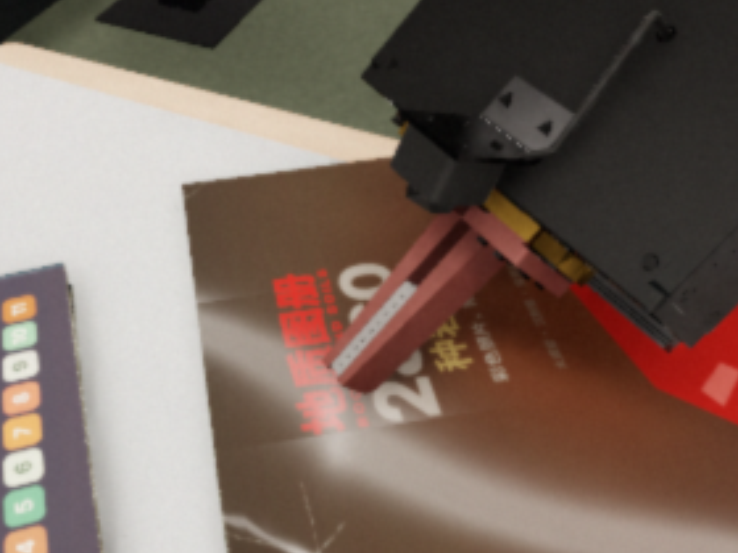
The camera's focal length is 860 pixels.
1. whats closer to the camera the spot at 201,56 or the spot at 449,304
spot at 449,304
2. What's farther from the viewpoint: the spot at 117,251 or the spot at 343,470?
spot at 117,251
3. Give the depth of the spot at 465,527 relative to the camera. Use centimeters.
27
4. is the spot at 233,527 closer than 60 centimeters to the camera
yes
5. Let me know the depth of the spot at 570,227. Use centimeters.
26
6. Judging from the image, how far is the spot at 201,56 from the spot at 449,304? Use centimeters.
152
